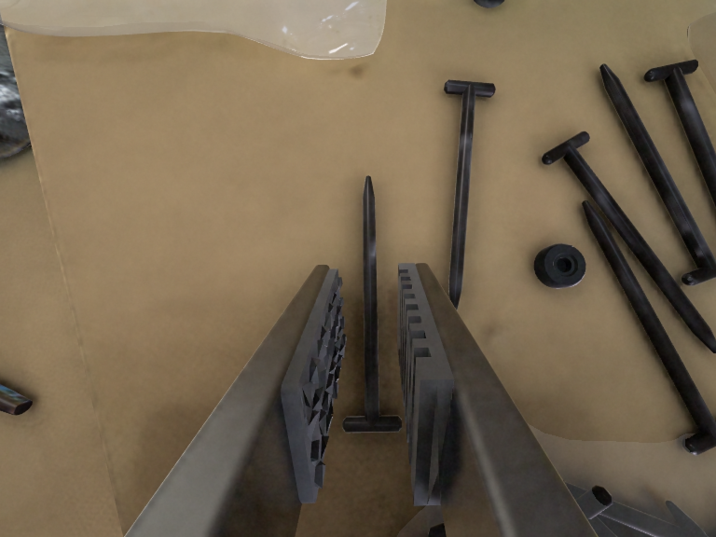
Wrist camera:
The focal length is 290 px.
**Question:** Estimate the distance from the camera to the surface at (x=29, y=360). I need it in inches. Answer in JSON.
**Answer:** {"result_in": 6.4}

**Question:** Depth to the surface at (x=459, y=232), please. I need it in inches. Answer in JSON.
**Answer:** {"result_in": 3.8}

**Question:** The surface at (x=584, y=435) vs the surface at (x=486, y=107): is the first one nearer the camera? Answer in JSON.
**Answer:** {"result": true}

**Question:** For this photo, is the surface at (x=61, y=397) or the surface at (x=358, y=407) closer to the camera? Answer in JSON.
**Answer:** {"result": "surface at (x=358, y=407)"}

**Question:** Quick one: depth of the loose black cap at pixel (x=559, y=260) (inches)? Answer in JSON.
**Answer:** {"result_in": 3.7}

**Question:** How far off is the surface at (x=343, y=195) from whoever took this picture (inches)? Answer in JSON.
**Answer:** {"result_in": 4.3}

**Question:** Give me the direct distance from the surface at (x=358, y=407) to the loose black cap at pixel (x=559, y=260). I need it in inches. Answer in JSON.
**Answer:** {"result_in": 3.4}

